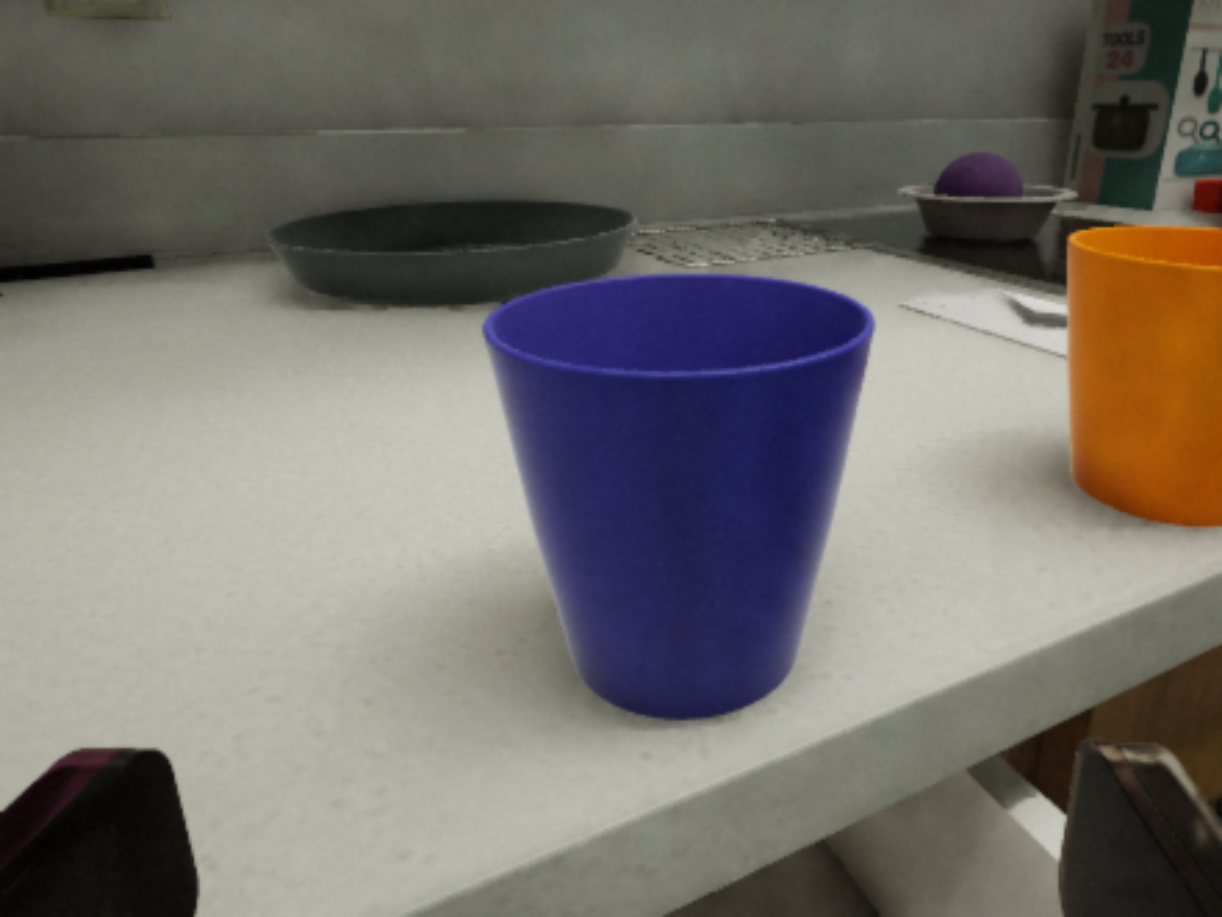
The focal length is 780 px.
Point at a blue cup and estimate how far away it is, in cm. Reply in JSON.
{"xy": [685, 433], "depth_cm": 12.4}
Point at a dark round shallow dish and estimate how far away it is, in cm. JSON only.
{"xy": [417, 236], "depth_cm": 66.0}
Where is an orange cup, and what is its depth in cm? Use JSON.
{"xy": [1159, 322], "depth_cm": 20.6}
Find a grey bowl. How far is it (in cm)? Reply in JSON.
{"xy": [998, 214], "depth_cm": 63.8}
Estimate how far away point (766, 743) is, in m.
0.152
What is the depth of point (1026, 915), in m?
0.214
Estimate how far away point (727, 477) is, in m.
0.129
